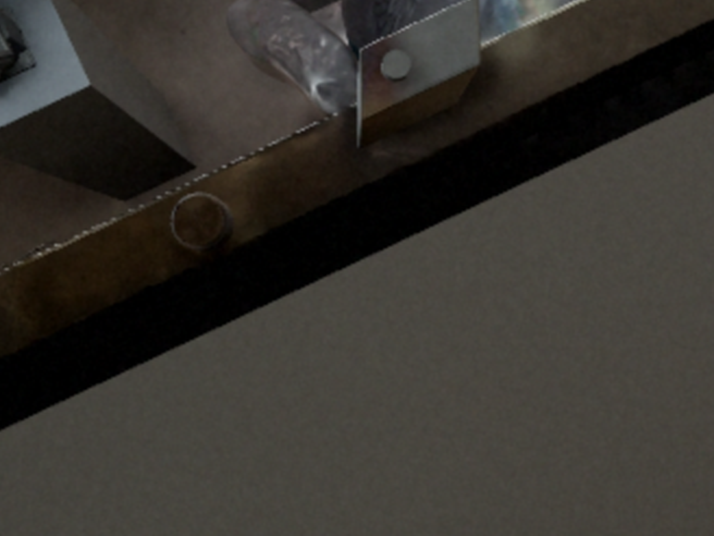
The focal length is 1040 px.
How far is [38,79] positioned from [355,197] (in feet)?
2.12

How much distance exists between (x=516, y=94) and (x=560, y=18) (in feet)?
0.45

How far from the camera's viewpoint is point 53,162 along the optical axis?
1.29 m

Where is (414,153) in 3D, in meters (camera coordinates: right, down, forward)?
(0.089, -0.177, 1.601)

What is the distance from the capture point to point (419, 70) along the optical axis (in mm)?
1319

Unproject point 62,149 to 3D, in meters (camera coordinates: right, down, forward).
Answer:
(-0.355, -0.143, 1.245)

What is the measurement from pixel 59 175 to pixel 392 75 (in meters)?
0.46

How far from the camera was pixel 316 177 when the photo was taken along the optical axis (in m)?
1.60

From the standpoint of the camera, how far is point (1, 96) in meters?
1.04

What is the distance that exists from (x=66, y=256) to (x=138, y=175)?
0.17 metres

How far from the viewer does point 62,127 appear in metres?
1.15

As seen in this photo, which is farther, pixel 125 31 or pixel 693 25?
pixel 125 31

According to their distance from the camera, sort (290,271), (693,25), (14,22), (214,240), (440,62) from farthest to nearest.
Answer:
(290,271) > (693,25) > (214,240) > (440,62) > (14,22)

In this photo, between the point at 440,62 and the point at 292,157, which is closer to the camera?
the point at 440,62

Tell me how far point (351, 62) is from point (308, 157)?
16.2cm

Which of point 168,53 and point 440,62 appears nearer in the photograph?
point 440,62

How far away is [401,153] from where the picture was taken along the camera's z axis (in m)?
1.60

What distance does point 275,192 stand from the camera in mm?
1597

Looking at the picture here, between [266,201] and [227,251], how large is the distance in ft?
0.32

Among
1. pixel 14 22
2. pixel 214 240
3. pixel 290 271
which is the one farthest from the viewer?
pixel 290 271

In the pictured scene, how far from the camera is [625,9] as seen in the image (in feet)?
5.28

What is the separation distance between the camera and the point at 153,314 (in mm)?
1807

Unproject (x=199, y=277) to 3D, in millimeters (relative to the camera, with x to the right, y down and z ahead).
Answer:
(-242, 15, 1594)
